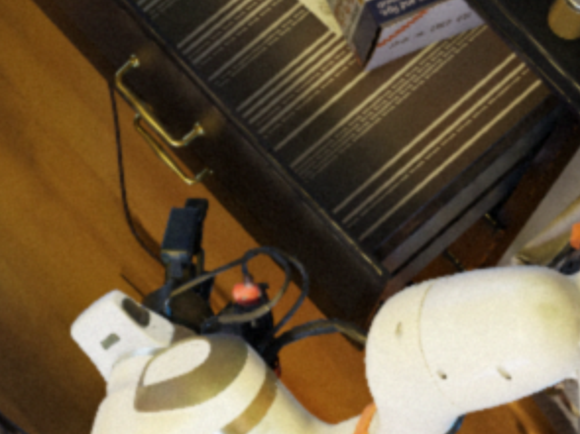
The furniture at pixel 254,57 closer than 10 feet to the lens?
yes
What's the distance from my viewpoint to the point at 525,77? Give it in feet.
~8.3 feet
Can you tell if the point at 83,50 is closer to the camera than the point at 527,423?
yes
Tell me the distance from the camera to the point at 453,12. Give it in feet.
~8.0 feet
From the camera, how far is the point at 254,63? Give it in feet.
~8.2 feet
